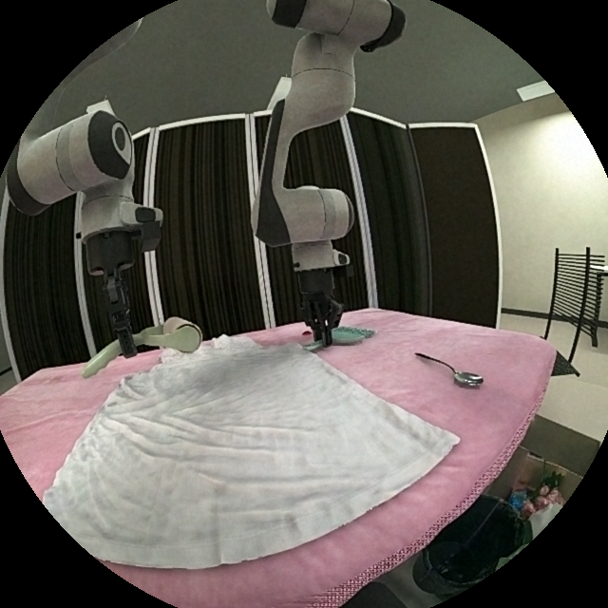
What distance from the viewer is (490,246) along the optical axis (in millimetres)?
1004

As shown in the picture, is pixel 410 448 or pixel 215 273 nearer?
pixel 410 448

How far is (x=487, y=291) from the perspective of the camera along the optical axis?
1062mm

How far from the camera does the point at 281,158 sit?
0.294m

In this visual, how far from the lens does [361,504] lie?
0.121m

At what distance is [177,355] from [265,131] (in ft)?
3.486

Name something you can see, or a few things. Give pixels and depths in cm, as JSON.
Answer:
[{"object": "green brush", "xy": [344, 337], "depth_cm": 50.9}, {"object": "green lint roller", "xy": [188, 332], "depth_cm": 27.6}, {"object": "metal spoon", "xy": [471, 378], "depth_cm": 25.4}]

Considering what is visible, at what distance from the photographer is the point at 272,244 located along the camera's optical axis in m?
0.362

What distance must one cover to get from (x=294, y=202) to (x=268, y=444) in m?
0.331

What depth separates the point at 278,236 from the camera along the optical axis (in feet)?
1.127

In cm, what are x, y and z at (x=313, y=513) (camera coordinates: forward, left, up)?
(11.9, -0.7, -15.8)

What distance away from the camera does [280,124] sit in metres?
0.265

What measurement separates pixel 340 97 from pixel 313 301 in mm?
405

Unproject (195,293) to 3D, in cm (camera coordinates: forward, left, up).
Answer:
(90.8, 47.3, 4.7)

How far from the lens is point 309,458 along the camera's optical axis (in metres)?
0.182

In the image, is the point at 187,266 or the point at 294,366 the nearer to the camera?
the point at 294,366

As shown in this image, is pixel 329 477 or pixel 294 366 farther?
pixel 294 366

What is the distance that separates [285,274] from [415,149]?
1114 mm
